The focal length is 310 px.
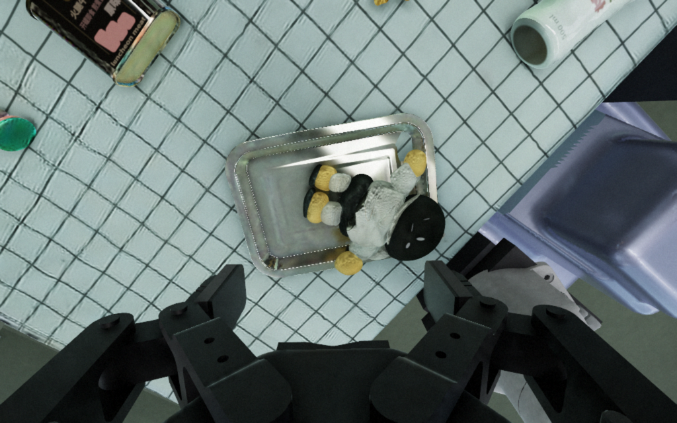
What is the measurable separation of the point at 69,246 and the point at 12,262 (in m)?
0.078

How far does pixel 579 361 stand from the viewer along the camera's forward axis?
0.075 metres

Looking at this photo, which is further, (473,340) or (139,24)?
(139,24)

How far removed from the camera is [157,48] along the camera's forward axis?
1.077 ft

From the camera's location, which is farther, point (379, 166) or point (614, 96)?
point (614, 96)

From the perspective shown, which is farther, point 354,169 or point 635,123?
point 635,123

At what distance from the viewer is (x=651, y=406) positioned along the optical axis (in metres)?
0.062

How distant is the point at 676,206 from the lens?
410 millimetres

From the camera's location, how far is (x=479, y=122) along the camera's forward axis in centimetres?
38.1

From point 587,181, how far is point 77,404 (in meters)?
0.684

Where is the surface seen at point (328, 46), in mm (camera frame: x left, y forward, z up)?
(11, 345, 184)

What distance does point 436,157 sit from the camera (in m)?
0.391

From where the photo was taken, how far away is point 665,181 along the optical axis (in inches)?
16.94

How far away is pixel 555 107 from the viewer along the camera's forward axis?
38.0 centimetres

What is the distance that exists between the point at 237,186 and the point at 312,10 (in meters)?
0.213

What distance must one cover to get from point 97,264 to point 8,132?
0.575ft

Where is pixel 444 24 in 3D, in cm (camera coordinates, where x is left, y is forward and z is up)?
(-11.9, 34.6, 21.0)
